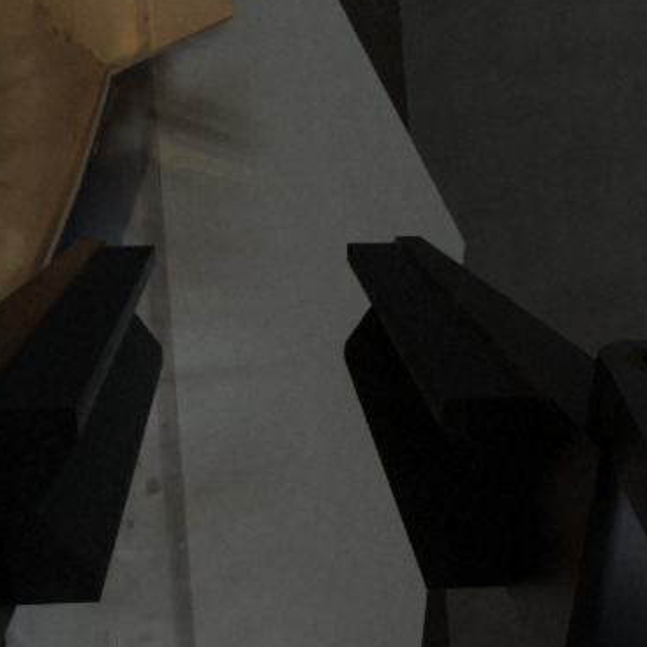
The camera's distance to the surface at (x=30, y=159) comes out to 51.5 centimeters.
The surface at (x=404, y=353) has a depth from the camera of 7.7 centimeters.
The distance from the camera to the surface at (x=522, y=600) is 6.5 centimeters.
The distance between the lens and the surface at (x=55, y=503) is 6.5 centimeters.
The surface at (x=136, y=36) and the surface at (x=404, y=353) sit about 60.7 centimeters from each other.
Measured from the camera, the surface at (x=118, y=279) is 9.7 centimeters away.
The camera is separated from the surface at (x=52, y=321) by 8.0 centimeters.
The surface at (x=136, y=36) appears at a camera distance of 61.8 centimeters.
